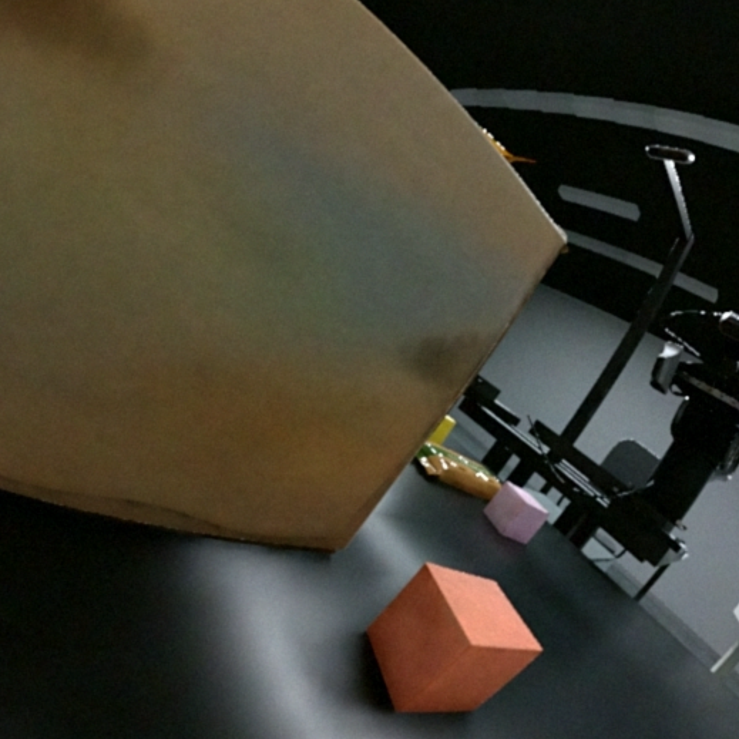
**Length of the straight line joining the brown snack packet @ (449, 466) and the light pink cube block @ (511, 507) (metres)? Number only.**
0.064

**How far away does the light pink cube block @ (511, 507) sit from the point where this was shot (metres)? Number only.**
0.315

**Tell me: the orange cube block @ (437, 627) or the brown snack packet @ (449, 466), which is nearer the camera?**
orange cube block

